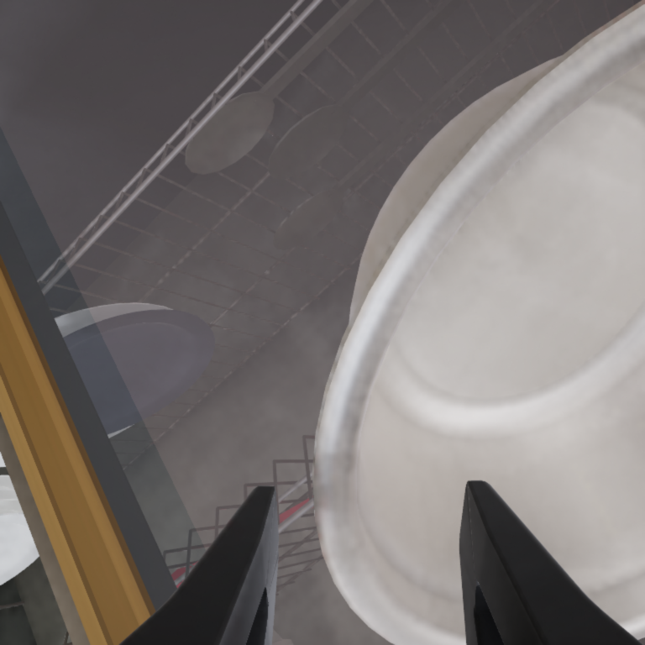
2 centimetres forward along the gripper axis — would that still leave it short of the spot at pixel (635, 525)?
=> Yep.
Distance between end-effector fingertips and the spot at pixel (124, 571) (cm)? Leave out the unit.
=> 29.4
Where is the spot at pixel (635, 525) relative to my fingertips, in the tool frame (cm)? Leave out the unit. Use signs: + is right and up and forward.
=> 6.8, -5.3, 5.0
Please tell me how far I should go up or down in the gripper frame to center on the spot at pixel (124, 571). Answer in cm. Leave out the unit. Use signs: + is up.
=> -21.5
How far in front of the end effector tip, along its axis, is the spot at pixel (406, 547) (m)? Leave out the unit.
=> 0.021
